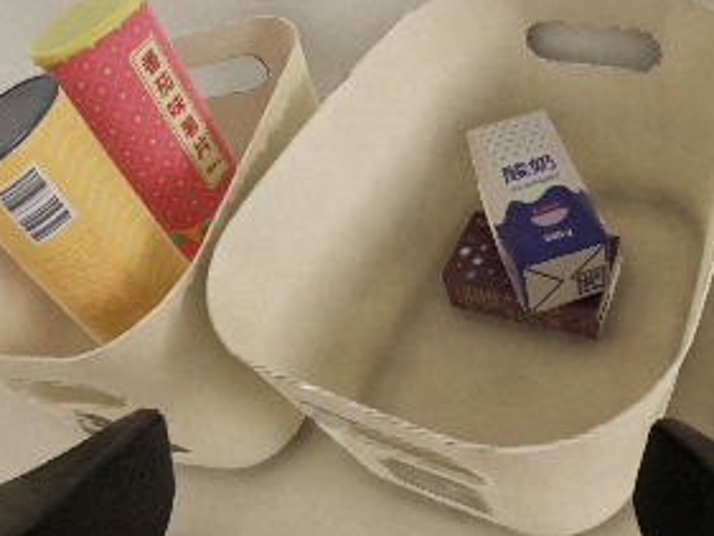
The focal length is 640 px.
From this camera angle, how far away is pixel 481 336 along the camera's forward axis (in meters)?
0.35

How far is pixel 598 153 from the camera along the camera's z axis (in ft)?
1.19

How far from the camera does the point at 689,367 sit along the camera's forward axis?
0.29 m

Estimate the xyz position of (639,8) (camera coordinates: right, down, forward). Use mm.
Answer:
(138, -130, 281)

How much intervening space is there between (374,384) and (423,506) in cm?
7.6

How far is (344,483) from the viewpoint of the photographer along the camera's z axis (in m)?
0.32

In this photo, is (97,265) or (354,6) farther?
(354,6)

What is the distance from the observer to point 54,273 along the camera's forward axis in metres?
0.27

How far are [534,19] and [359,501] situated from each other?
27.2 centimetres

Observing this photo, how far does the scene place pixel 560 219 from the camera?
0.926ft

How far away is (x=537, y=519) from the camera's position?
0.758 ft

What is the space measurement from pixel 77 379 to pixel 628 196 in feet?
1.06

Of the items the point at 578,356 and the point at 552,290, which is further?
the point at 578,356

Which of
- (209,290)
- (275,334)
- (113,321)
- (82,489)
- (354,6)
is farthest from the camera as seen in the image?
(354,6)

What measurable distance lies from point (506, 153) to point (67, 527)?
0.28m

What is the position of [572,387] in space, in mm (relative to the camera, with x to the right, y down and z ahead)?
(108, 61, 308)

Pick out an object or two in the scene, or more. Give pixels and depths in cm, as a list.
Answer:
- cream bin [435, 422]: 32.2 cm
- orange chips can [39, 194]: 24.3 cm

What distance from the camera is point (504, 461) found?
0.550 feet
